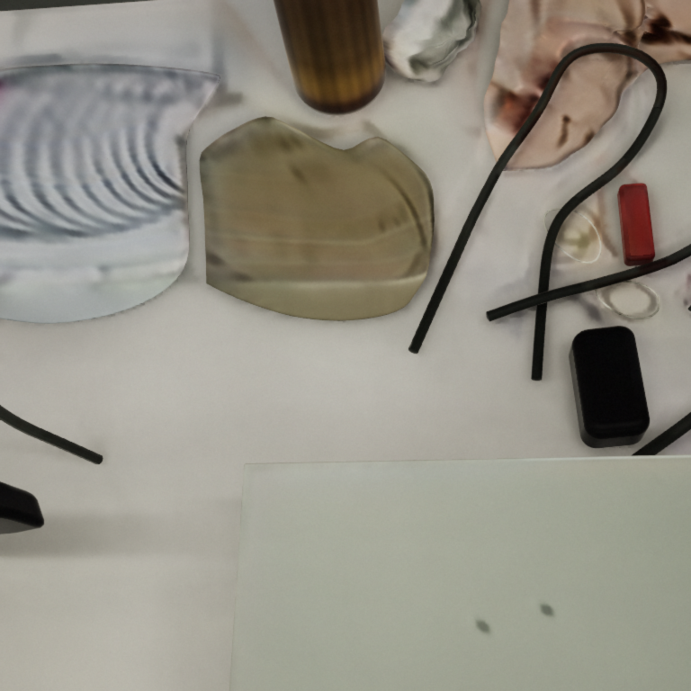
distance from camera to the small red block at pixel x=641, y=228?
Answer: 66.7 cm
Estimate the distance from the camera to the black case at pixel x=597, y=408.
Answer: 60.0 cm
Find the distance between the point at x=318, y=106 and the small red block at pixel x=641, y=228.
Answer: 25.7 cm
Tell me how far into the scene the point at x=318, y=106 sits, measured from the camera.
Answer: 74.6 cm
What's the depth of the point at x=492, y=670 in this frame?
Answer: 44.9 cm
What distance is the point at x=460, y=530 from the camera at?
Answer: 47.8 cm
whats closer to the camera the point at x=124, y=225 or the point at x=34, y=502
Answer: The point at x=34, y=502
